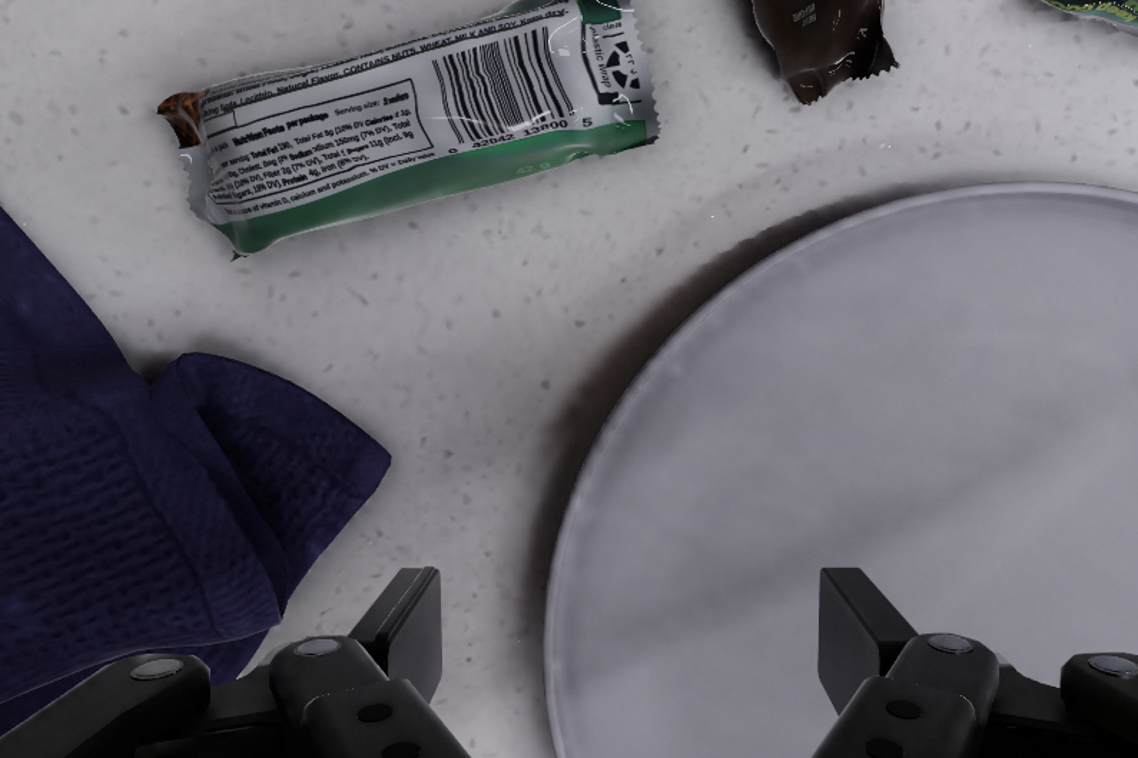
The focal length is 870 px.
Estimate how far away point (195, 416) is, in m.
0.237
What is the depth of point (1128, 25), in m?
0.237
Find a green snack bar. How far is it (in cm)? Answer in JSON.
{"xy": [546, 106], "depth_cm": 22.4}
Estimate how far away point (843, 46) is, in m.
0.230
